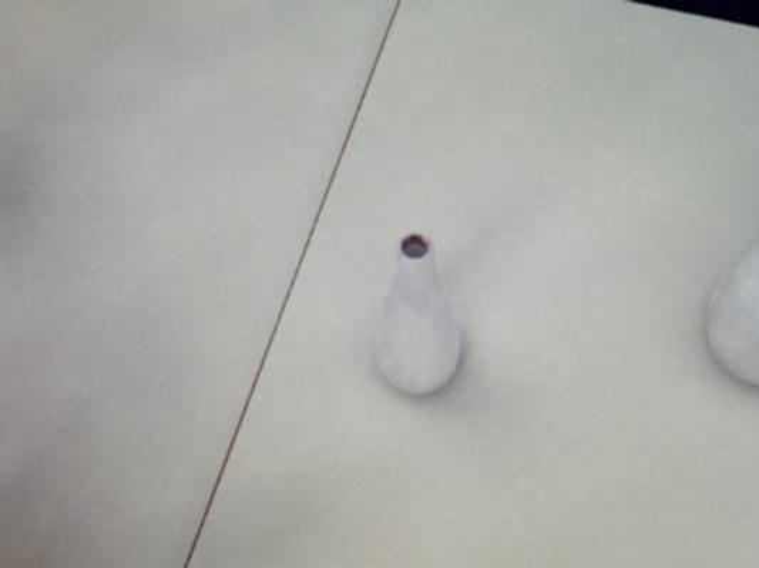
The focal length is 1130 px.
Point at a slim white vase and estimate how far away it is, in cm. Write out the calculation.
Pixel: (415, 366)
Endpoints: (380, 313), (454, 313)
Size in the image = 454 − 380 = 74 px
Actual size ≈ 4.1 cm
Distance from the camera = focal length × actual size / size in the image = 1130 × 4.1 / 74 = 62.6 cm
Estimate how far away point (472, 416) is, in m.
0.664
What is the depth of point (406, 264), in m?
0.567
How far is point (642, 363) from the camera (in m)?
0.684
